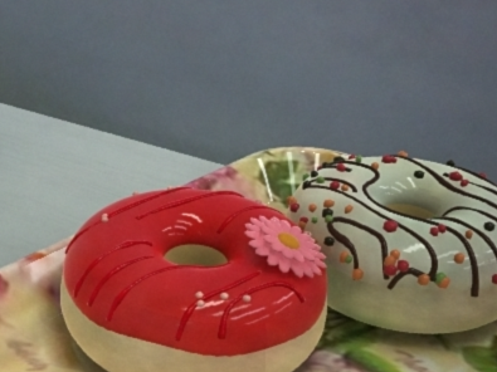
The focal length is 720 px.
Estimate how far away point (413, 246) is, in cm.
17.7
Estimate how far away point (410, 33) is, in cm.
31.2
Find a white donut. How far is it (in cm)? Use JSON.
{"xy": [454, 249], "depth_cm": 17.7}
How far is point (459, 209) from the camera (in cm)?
19.5
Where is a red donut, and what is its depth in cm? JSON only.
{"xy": [171, 273], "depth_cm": 16.1}
